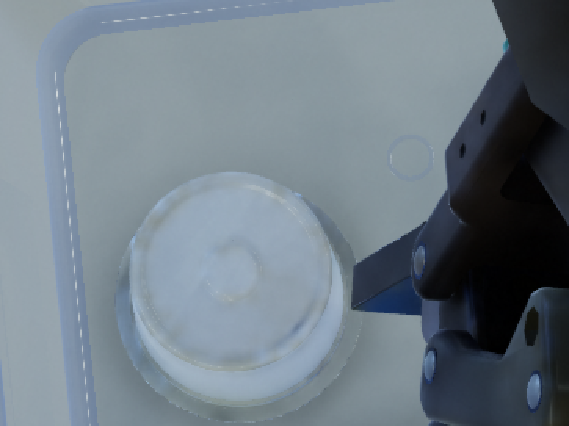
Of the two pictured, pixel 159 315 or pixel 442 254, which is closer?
pixel 442 254

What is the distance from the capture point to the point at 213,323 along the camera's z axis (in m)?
0.824

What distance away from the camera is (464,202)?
66.6 centimetres

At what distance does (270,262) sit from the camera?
0.825 m

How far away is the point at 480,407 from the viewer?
657 mm

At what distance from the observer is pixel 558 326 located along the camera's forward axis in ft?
2.079

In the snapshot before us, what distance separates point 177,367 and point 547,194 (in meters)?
0.183

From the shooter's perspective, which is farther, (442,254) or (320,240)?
(320,240)

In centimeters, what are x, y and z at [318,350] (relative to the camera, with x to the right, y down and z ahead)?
(0.7, 2.6, 84.9)

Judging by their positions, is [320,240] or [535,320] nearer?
[535,320]

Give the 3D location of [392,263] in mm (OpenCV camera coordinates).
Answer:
(17, 8, 714)

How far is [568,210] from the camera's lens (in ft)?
2.093

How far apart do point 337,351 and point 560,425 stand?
0.239 m

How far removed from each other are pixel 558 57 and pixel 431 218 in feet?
0.310

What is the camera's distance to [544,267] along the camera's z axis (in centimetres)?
68.3

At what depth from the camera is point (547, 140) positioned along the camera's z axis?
0.648 metres
